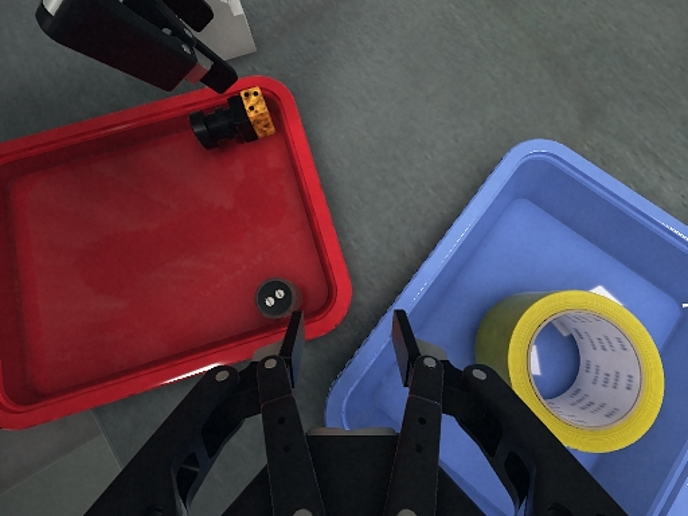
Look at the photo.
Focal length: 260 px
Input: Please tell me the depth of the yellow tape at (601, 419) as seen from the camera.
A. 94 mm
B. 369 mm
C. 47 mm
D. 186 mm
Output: D.
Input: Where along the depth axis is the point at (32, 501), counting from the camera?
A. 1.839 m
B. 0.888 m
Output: B.
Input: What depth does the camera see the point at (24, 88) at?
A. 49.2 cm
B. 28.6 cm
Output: B.
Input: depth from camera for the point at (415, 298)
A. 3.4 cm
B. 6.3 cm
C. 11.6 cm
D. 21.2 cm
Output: D.
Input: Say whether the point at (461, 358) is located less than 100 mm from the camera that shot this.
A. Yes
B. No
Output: B.
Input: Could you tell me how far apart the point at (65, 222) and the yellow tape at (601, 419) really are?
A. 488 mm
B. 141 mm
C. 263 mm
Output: A.
